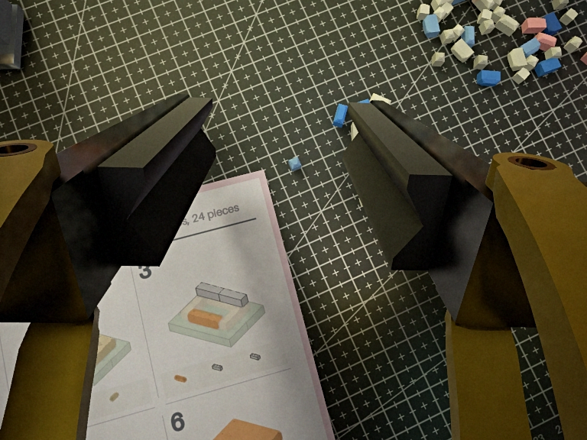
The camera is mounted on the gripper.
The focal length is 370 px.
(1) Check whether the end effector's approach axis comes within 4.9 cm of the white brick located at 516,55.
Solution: Nope
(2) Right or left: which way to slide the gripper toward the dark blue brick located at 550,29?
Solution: Right
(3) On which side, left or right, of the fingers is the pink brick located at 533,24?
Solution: Right
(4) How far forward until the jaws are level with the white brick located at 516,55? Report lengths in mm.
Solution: ~41 mm
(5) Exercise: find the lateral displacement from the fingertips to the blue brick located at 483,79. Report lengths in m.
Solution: 0.086 m right
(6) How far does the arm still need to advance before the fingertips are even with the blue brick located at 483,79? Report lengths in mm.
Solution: ~35 mm
